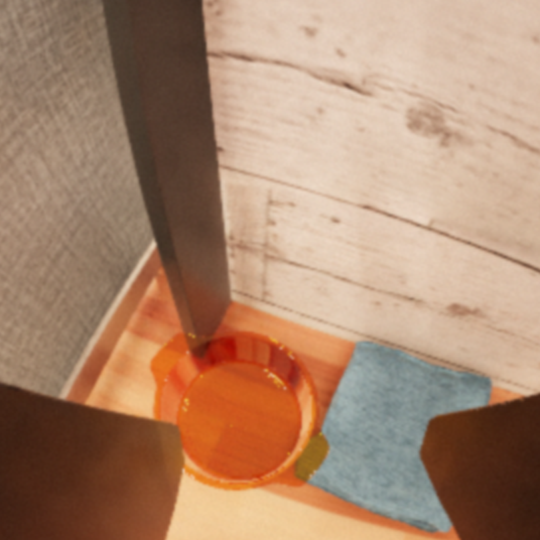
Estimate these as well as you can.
For the surface at 483,118, give the up-or-down offset from the gripper's boresight in the wrist image.
(1) down 0.074 metres
(2) up 0.074 metres
2
How far forward is the orange clear toy pot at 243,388, measured from the fingertips along where the gripper points?
(1) 0.507 metres
(2) 0.131 metres
(3) 0.258 metres
2
left or right for the orange clear toy pot
(1) left
(2) right
1
How far forward along the tool axis does the surface at 483,118 sit relative to the gripper's fingertips?
(1) 0.043 metres
(2) 0.087 metres
1
Give the depth of the surface at 344,296 relative to the camera.
(1) 0.147 metres
(2) 0.206 metres
(3) 0.289 metres
(4) 0.105 metres
2
By how much, and which way, is the surface at 344,296 off to the side of the gripper?
(1) right 0.034 metres
(2) left 0.034 metres
1
